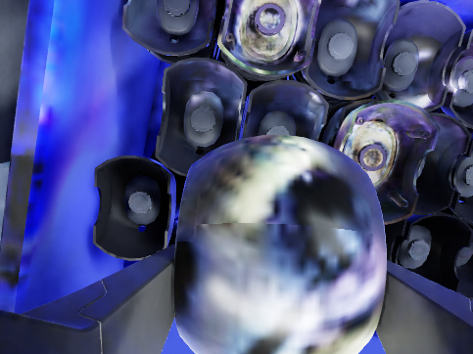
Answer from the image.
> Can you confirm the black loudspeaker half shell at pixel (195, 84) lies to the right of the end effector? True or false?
false
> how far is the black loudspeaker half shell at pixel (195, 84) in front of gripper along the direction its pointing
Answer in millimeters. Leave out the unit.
163
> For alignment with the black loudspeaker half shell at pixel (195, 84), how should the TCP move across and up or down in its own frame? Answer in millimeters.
left by 50 / up by 63
